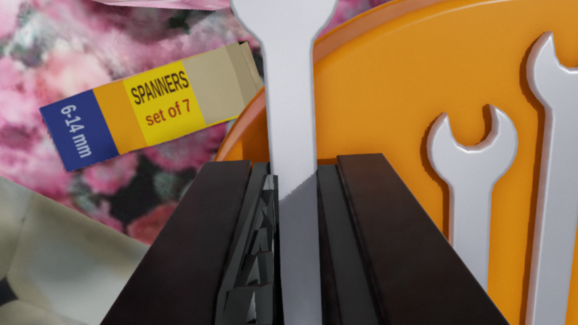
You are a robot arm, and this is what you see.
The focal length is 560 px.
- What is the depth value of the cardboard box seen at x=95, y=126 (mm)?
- About 291 mm from the camera.
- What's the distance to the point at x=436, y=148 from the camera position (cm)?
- The point at x=436, y=148 sits about 8.2 cm away.
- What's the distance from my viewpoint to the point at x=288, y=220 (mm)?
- 77 mm.
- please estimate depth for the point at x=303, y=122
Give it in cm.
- Depth: 7.3 cm.
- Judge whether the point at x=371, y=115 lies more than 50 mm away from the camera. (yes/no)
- Yes
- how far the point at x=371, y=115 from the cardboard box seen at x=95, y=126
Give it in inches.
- Just about 9.3 in.
